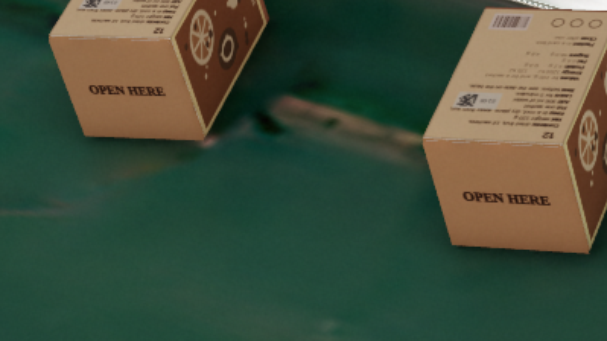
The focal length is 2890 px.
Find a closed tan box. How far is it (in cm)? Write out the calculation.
Pixel: (513, 165)
Edge pixels: (525, 249), (540, 9)
Apparent size = √((540 - 525)² + (249 - 9)²) = 240 px
Physical size ≈ 12.4 cm
Depth = focal length × physical size / apparent size = 2890 × 12.4 / 240 = 149.3 cm
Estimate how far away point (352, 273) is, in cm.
145.1
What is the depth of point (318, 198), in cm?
150.4
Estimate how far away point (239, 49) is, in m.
1.599
